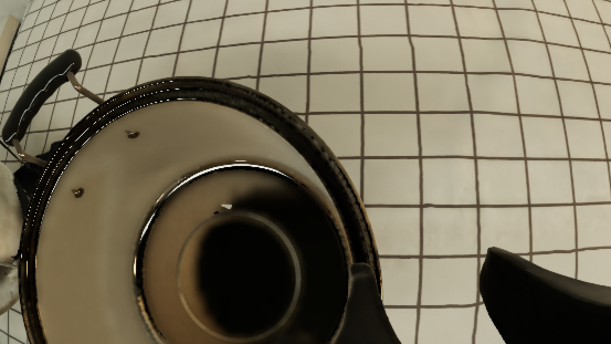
**By how much should the gripper move forward to bring its tips level with the black rack seen at x=33, y=172 (mm)?**
Approx. 234 mm.

**In the image from the wrist camera, what shift lines the gripper up on the surface at x=560, y=134 (mm)?**
Slide 186 mm right and 33 mm up.

**To center the gripper on the black rack seen at x=33, y=172, go left or right?**
Left, as far as I can tell.

**How far does the hand have to reach forward to get level with the surface at x=560, y=134 (mm)?**
Still 143 mm.

